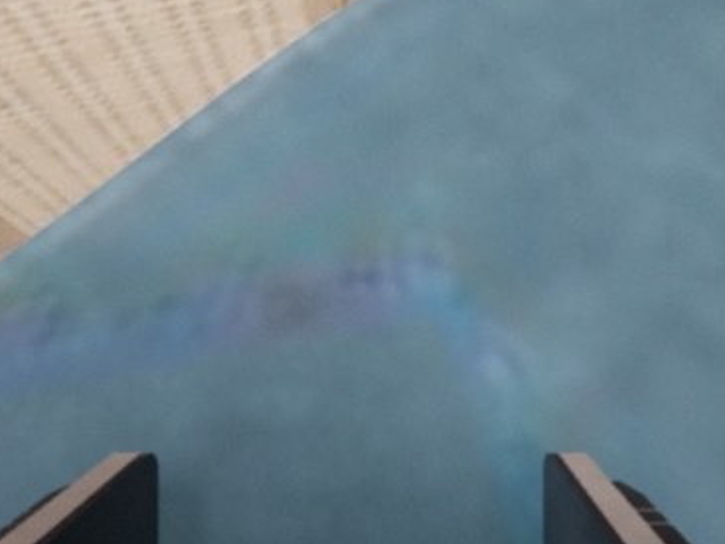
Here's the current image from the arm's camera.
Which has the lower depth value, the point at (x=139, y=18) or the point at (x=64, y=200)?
The point at (x=139, y=18).
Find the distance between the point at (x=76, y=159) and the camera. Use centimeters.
~64.9 cm.
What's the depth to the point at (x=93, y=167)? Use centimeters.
~67.0 cm.
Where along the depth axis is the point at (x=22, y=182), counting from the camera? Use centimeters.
~66.8 cm.
